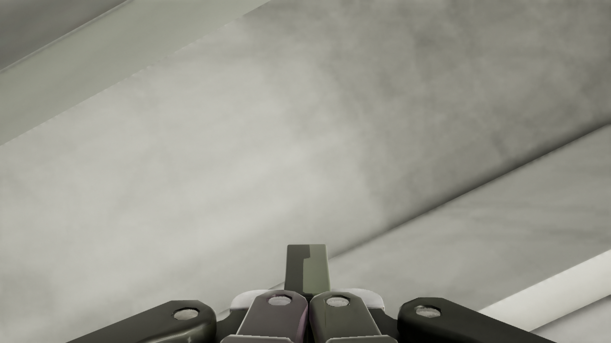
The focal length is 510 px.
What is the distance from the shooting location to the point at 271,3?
216mm

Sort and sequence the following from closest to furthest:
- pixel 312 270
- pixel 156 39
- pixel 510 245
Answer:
pixel 156 39
pixel 312 270
pixel 510 245

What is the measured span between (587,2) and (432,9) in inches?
2.55

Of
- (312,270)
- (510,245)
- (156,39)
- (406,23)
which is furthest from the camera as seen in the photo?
(406,23)

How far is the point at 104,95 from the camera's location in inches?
8.77

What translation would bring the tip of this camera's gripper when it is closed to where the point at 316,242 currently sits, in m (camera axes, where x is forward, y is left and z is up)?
(0.078, -0.005, 0.000)

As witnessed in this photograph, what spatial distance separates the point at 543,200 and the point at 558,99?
0.063 m

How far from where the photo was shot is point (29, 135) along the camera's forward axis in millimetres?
226

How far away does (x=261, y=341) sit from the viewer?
0.270ft

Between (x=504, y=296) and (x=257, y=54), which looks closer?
(x=504, y=296)

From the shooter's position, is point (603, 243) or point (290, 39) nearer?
point (603, 243)

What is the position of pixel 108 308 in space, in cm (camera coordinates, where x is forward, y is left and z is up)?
(23.8, 9.2, -6.4)

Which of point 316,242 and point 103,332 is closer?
point 103,332

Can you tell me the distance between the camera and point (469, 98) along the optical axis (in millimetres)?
221

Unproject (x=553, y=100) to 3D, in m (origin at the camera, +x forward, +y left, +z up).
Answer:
(0.221, -0.107, 0.031)

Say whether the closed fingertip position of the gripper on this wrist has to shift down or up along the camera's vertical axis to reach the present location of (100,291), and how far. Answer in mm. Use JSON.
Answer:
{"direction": "down", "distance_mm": 24}

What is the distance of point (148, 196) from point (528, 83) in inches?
6.86

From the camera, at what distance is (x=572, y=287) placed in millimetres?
134

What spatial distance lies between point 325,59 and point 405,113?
42 mm

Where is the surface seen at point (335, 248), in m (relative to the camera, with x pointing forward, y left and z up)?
(0.232, -0.014, -0.035)

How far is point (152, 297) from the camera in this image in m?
0.237

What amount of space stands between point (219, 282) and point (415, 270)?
0.323ft

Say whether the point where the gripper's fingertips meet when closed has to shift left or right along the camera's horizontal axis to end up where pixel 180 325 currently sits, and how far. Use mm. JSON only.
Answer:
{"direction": "left", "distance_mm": 24}

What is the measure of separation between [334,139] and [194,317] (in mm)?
137

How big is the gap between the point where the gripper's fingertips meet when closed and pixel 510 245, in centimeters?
6.5

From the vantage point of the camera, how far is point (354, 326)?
0.096m

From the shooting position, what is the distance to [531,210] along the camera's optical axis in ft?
0.581
